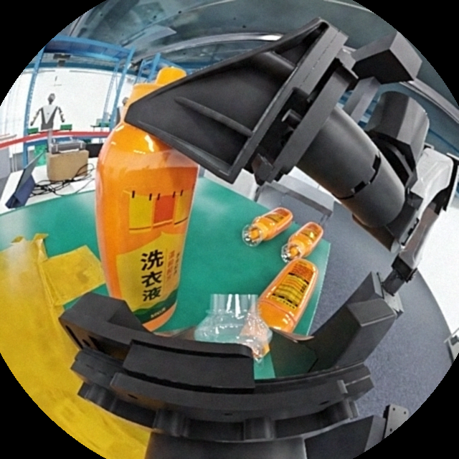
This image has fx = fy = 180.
Operator: The distance from the gripper fingertips to the orange bottle seen at 270,221 is what, in mm?
Robot: 442 mm.
